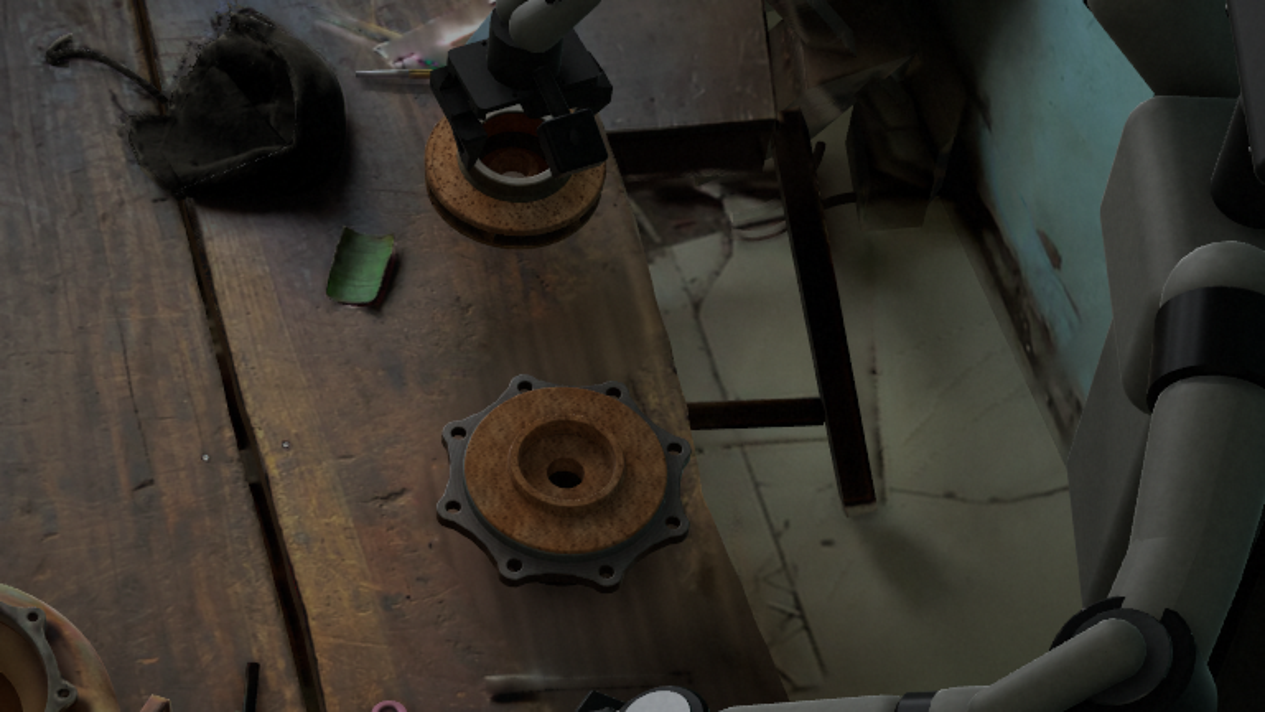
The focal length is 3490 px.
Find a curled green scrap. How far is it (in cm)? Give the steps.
Position in the image: (351, 277)
Edges: (333, 261), (386, 272)
Size in the image = √((386 - 333)² + (272 - 261)²) = 54 px
Actual size ≈ 4.4 cm
Depth = focal length × actual size / size in the image = 3490 × 4.4 / 54 = 284.4 cm
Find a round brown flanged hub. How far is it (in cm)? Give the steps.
Position in the image: (555, 503)
Edges: (449, 475), (680, 491)
Size in the image = √((680 - 449)² + (491 - 475)²) = 232 px
Actual size ≈ 17.0 cm
Depth = focal length × actual size / size in the image = 3490 × 17.0 / 232 = 255.7 cm
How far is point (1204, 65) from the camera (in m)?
2.334
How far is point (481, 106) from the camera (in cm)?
262.2
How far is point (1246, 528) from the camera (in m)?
2.045
